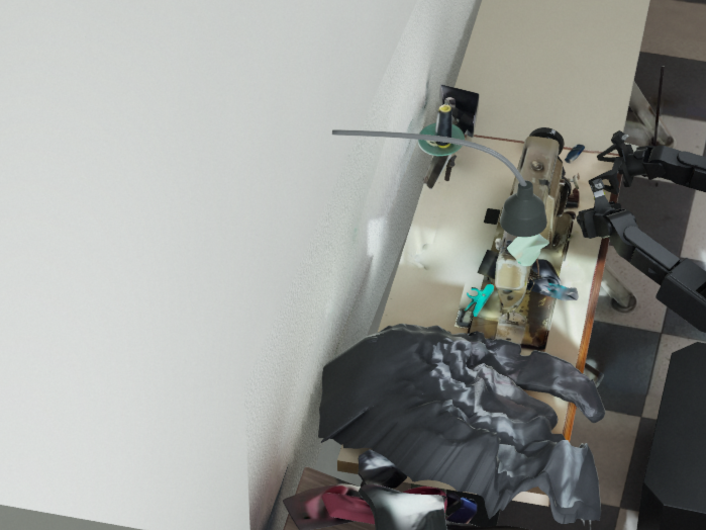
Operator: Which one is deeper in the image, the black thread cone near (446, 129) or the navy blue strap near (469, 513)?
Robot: black thread cone
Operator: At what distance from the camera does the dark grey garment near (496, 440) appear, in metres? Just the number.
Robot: 4.10
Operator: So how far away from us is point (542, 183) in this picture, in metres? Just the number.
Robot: 4.54
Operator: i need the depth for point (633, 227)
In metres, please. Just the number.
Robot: 4.52
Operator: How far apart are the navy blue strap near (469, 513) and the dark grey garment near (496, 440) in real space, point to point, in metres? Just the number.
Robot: 0.17
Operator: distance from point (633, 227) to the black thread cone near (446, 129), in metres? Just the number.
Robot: 0.59
